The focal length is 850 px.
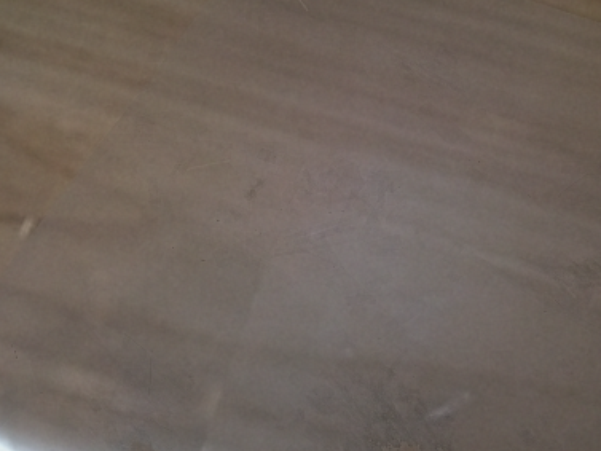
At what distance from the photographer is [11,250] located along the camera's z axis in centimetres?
16.3

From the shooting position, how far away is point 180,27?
6.59 inches

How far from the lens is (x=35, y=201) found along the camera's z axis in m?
0.164

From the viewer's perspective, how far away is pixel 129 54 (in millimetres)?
168

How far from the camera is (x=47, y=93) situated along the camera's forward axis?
0.552 ft
